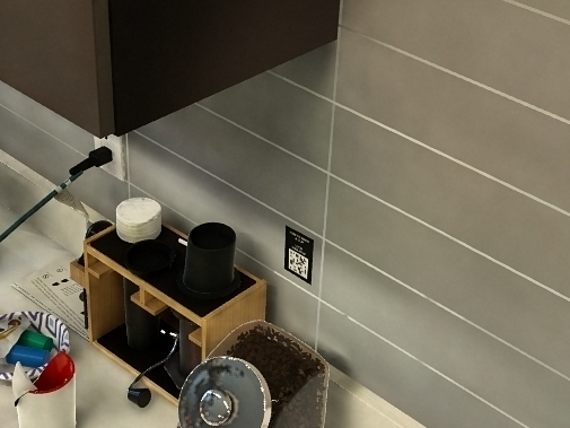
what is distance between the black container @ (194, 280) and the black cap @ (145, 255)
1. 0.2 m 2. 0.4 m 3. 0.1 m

3

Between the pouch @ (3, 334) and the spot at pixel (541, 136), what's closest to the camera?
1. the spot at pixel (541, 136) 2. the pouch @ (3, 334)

1

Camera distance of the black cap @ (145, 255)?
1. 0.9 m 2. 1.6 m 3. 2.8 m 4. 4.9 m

2

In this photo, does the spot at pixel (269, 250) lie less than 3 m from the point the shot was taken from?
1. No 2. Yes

2

